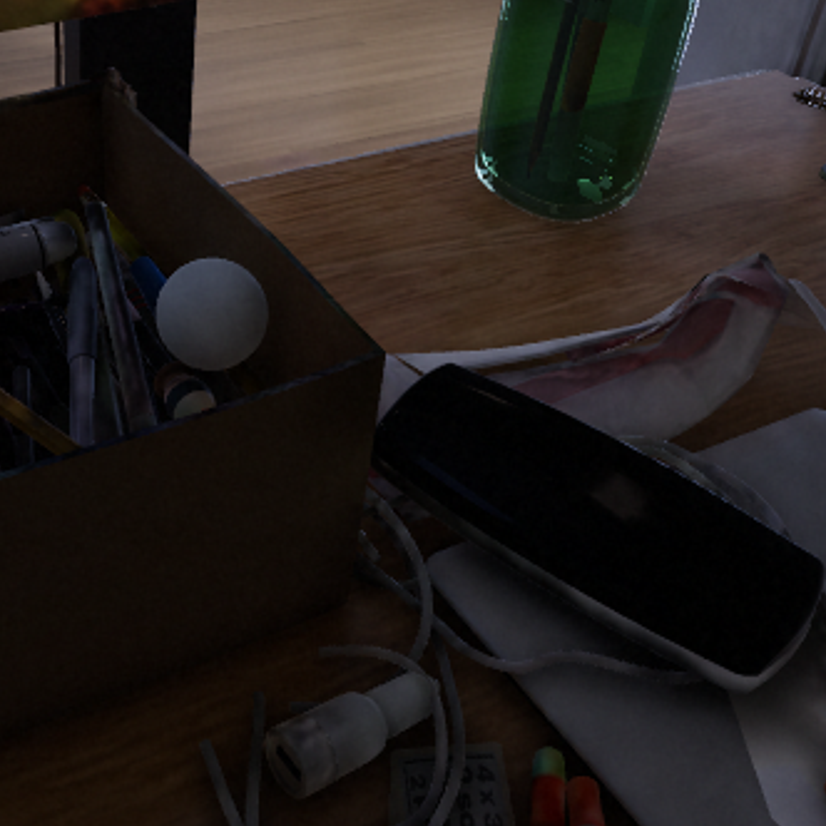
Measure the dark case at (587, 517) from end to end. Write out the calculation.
Physical span ~ 16.5 cm
Endpoints: (391, 405), (803, 641)
Span in the image = sqrt((803 - 391)**2 + (641 - 405)**2) = 475 px
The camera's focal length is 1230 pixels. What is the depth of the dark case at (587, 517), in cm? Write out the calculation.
Distance from the camera = focal length * physical span / span in the image = 1230 * 16.5 / 475 = 42.7 cm
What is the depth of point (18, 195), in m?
0.545
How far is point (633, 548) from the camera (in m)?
0.419
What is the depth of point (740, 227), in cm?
69.0
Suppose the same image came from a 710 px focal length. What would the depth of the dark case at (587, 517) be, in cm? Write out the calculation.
Distance from the camera = focal length * physical span / span in the image = 710 * 16.5 / 475 = 24.7 cm
